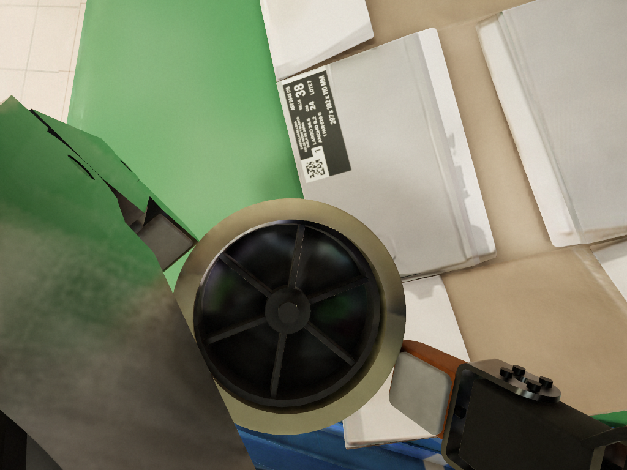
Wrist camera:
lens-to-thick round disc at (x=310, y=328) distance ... 14.0 centimetres
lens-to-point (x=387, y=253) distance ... 14.2 centimetres
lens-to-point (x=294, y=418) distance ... 13.6 centimetres
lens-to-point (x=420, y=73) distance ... 28.4 centimetres
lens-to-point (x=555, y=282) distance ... 26.0 centimetres
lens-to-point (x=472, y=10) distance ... 28.8 centimetres
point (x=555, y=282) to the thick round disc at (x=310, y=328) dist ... 21.5 centimetres
